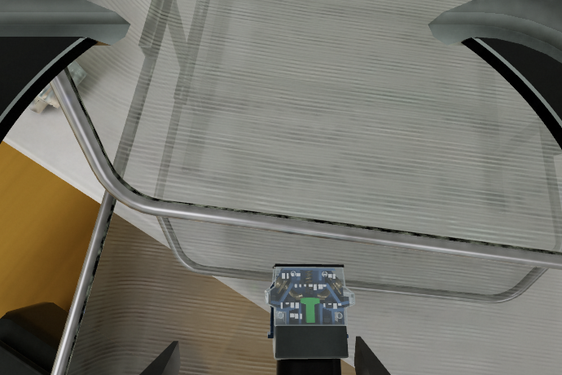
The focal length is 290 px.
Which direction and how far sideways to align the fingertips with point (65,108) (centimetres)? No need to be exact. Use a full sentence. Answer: The left/right displacement of point (65,108) relative to the tool tip is 6 cm to the left.
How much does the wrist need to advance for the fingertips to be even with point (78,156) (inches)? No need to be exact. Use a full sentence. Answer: Point (78,156) lies ahead of the gripper tips, along the gripper axis, by 7 in.
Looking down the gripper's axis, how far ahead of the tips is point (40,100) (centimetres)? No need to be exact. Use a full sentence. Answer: In the gripper's forward direction, the gap from the tips to point (40,100) measures 18 cm.
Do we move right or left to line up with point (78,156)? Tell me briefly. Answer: To grasp point (78,156), the jaws have to slide left.
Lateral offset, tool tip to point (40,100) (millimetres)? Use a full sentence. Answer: Lining my fingers up with point (40,100) takes a sideways move of 203 mm to the left.
